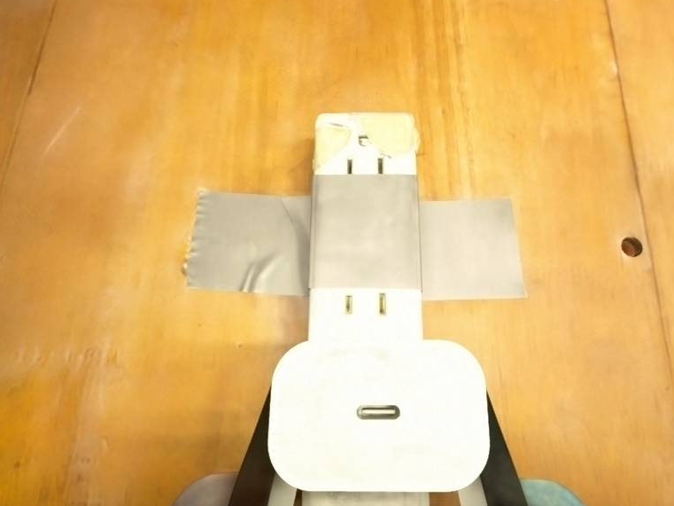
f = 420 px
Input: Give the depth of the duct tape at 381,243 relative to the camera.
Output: 161 mm
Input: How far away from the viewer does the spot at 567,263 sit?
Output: 179 mm
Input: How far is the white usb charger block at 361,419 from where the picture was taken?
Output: 80 mm
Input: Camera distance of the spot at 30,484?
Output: 178 mm
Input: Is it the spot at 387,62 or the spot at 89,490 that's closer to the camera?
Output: the spot at 89,490
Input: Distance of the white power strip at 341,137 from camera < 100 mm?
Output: no
